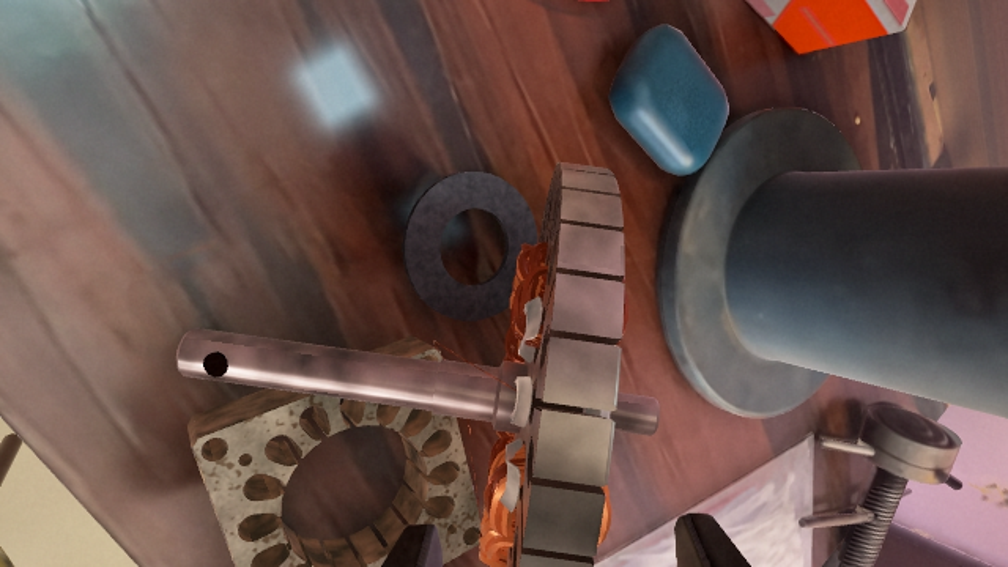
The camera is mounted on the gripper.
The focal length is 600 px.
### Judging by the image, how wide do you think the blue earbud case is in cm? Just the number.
5.0

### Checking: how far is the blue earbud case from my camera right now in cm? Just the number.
22.4

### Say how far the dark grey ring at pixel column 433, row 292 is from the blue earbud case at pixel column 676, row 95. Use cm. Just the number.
11.6

